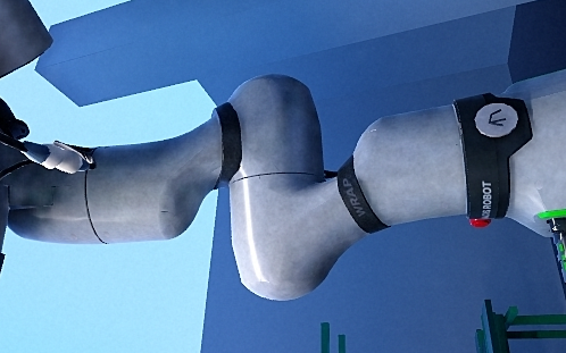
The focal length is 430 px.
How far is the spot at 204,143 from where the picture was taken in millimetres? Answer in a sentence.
It's 448mm away.
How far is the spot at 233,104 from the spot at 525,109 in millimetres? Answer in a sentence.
It's about 280mm.
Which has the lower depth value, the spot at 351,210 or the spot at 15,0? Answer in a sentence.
The spot at 15,0 is the nearer one.
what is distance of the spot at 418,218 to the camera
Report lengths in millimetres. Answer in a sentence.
Its depth is about 427mm.
